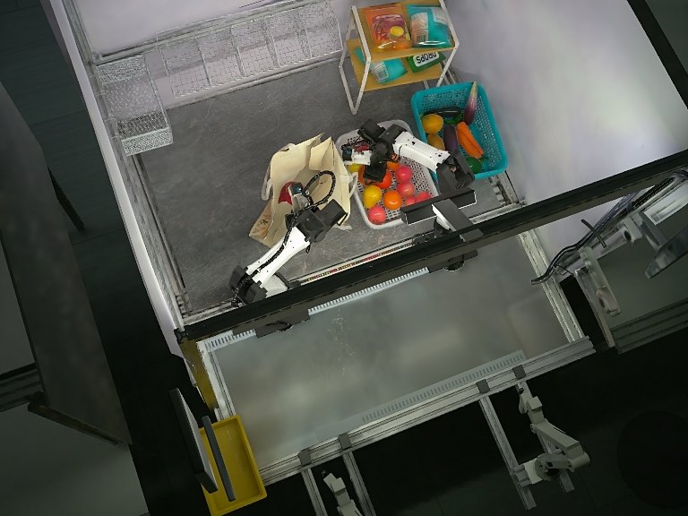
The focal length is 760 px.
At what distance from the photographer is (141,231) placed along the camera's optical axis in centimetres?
206.4

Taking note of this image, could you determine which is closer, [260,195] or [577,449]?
[577,449]

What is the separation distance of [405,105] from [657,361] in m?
1.639

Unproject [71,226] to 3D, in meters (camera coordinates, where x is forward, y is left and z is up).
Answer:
(3.239, 1.165, 0.136)

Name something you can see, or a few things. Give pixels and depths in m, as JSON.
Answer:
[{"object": "teal vegetable basket", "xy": [501, 167], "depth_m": 2.574}, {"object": "long purple vegetable", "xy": [468, 117], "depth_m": 2.674}, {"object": "shelf rack", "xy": [365, 81], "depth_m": 2.476}, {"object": "teal snack bag", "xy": [434, 25], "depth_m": 2.387}, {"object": "white mesh hanging basket", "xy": [133, 137], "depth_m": 2.159}]

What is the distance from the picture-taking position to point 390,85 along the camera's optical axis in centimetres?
254.8

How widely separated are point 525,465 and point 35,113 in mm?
2548

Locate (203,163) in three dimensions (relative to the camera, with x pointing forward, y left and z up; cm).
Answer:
(257.0, 47.5, 32.0)

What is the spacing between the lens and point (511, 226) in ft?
4.980

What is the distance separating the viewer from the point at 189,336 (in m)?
1.378

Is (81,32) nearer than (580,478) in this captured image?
Yes

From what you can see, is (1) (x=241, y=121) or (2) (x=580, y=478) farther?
(2) (x=580, y=478)

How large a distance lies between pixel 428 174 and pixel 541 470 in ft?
3.268

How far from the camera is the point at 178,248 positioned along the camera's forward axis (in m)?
2.469

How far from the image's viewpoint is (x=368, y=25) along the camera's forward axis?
7.845 feet

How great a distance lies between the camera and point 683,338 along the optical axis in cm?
336.7

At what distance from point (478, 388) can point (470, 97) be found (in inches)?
39.50

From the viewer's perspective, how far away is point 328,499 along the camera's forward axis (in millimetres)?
3003
